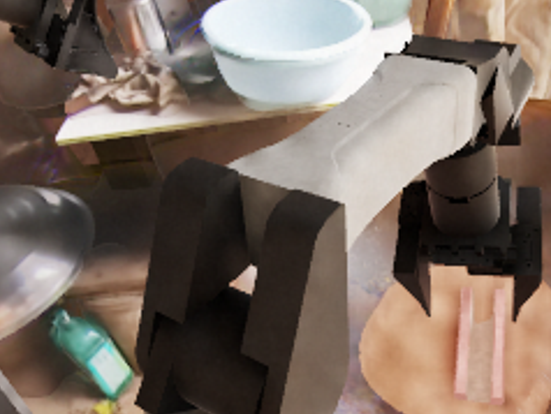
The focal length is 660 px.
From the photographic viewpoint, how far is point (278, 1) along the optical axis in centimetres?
107.8

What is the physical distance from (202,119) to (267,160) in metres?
0.718

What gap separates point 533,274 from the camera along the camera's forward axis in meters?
0.545

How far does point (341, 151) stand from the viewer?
33.6 centimetres

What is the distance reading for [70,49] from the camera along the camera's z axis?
2.234 ft

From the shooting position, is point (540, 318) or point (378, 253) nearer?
point (540, 318)

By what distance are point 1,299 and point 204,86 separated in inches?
23.64

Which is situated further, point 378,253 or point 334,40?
point 334,40

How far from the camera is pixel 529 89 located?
1.762 ft

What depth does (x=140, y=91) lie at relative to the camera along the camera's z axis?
1.071m

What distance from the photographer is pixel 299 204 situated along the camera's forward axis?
288 millimetres

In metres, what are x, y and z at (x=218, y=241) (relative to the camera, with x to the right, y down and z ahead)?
(-0.027, 0.017, 0.323)

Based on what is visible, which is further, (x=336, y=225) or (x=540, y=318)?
(x=540, y=318)

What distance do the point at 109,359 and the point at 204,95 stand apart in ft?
2.399

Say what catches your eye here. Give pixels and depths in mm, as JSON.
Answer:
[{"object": "pink grey block", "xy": [473, 380], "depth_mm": 666}, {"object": "wooden post", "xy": [478, 10], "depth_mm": 1138}]

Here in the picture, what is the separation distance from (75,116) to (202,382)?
2.859 ft

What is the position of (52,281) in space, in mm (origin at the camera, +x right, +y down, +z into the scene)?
(-454, 150, 1360)

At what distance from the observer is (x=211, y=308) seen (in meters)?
0.326
